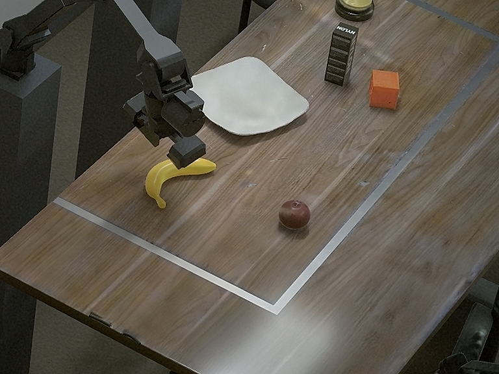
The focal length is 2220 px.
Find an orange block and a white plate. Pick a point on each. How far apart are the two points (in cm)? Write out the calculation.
Orange block: at (380, 89), depth ~ 448.0 cm
White plate: at (255, 94), depth ~ 449.1 cm
Gap across the image ~ 25.3 cm
Depth gap = 449.1 - 448.0 = 1.1 cm
Distance = sqrt(gap across the image**2 + depth gap**2) = sqrt(25.3**2 + 1.1**2) = 25.3 cm
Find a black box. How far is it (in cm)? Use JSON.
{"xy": [339, 45], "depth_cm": 448.6}
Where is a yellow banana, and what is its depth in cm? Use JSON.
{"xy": [161, 171], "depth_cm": 423.3}
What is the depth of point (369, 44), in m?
4.675
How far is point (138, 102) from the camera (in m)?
4.195
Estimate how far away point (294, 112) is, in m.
4.439
